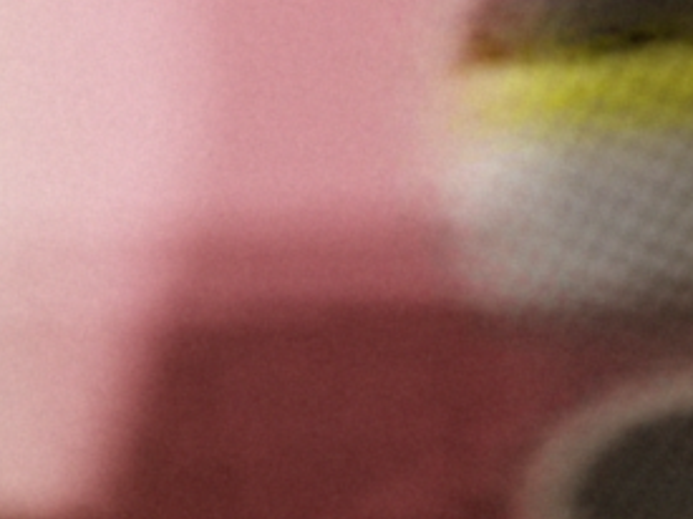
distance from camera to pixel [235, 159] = 9 centimetres
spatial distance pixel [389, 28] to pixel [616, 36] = 1 centimetre
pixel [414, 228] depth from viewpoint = 9 centimetres
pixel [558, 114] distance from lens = 9 centimetres
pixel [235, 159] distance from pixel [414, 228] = 1 centimetre
